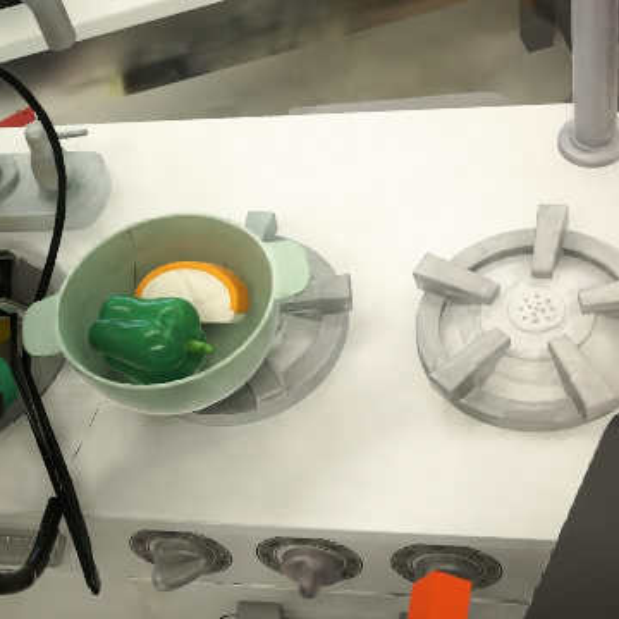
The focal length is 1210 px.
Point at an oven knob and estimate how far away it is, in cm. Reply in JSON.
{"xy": [169, 576], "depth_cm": 67.0}
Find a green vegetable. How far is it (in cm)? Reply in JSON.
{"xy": [129, 325], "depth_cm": 63.2}
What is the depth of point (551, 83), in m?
2.012
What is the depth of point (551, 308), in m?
0.649
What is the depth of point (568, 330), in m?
0.641
